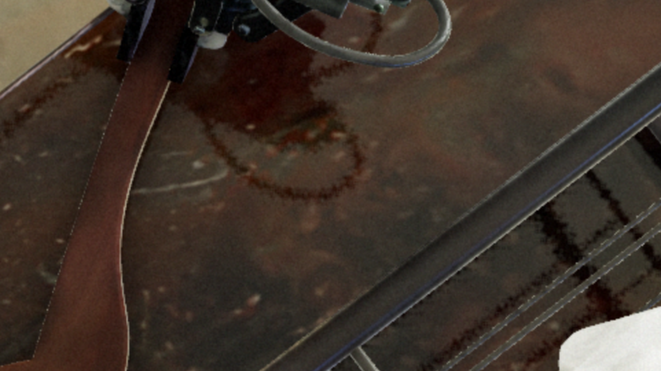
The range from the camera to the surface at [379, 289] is 1.08 m.
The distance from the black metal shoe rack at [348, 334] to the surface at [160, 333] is 0.33 m.
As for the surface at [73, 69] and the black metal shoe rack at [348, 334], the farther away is the surface at [73, 69].
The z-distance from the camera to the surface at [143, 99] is 1.37 m.
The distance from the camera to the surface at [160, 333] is 1.39 m.
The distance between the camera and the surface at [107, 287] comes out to 1.36 m.
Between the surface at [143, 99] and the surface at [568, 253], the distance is 0.21 m.
